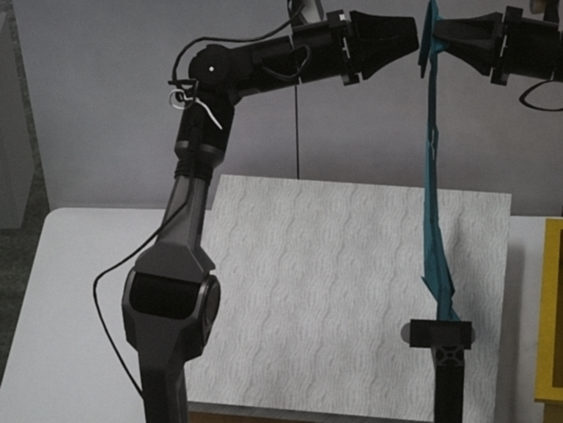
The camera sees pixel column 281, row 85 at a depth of 1.93 meters.
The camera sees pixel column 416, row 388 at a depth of 2.25 meters.
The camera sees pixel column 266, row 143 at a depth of 2.60 meters.
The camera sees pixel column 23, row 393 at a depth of 2.41 meters.
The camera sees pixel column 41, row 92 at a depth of 2.56 meters.
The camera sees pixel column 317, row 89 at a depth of 2.52 meters.
